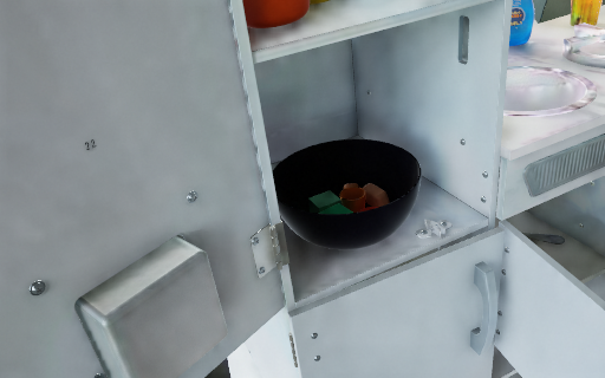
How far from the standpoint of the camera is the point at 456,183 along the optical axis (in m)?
0.610

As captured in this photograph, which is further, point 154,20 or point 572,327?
point 572,327

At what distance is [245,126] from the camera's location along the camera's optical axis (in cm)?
40.1

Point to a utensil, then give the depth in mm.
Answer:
[559, 239], 803 mm

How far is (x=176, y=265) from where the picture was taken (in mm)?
352

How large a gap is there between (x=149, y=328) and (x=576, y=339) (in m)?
0.402

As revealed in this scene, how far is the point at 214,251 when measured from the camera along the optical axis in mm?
412

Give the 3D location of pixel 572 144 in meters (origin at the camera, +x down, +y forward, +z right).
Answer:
(-0.048, 0.572, 0.294)

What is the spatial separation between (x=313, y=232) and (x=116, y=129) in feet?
0.833

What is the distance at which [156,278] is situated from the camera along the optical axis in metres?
0.342

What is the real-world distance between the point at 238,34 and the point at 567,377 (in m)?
0.465

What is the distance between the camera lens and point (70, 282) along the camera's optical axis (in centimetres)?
32.4

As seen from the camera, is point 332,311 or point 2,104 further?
point 332,311

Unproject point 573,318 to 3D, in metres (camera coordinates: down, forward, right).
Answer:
(0.123, 0.501, 0.258)

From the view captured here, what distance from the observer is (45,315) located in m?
0.318

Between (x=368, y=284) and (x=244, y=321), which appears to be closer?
(x=244, y=321)

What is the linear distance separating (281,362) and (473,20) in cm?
42.4

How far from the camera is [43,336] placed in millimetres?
320

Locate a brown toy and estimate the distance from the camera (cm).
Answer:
[373, 194], 59.9 cm
